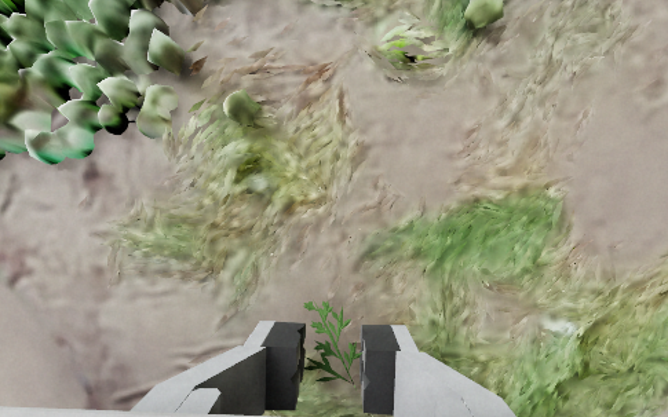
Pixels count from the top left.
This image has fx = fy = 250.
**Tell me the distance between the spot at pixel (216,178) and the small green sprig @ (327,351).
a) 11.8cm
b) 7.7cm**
b) 7.7cm

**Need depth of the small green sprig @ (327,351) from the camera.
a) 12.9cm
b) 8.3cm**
b) 8.3cm

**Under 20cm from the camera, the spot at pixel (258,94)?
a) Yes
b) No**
a) Yes

